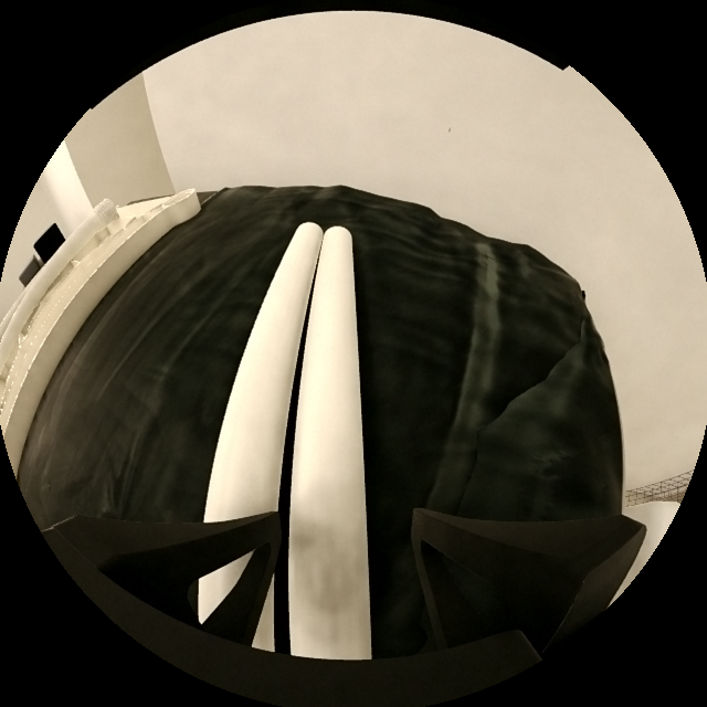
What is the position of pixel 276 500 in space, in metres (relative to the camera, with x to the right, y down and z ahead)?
(-0.036, 0.070, 0.099)

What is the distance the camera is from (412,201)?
27.3 cm

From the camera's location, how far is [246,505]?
0.279 ft

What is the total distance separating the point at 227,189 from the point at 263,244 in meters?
0.24

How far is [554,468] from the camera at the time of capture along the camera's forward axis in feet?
0.31

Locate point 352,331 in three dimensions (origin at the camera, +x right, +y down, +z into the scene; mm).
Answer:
(0, -13, 145)

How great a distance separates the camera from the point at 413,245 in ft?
0.76

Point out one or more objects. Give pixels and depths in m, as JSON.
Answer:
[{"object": "white table leg", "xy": [329, 362], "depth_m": 0.124}]

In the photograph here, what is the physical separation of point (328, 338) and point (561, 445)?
0.15 meters

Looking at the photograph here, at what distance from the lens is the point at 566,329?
18.0cm

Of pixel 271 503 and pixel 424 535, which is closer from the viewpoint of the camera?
pixel 424 535

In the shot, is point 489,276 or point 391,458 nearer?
point 391,458

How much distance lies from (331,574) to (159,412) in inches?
6.09

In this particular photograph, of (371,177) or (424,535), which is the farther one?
(371,177)

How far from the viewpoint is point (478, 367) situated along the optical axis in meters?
0.16

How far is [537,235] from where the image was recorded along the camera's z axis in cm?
22.5

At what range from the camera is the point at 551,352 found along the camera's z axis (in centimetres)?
16.6

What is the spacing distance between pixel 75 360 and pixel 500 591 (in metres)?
0.38
